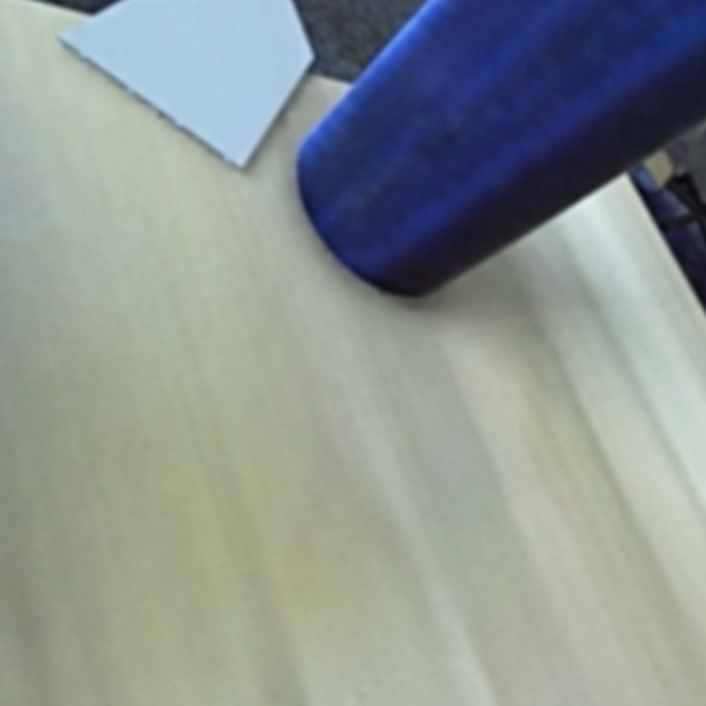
Can you tell how far point column 61, row 104 is from the camera?
=> 181 mm.
So how far away from us is point column 157, row 178 in this picture?
=> 190 mm.
What distance separates the paper slip at column 209, row 43 from the camera?
=> 222 mm.
What's the depth of point column 491, row 426 in this frame?
=> 227 mm.
Tell me the distance from the viewpoint to point column 45, row 369.
=> 151 mm.
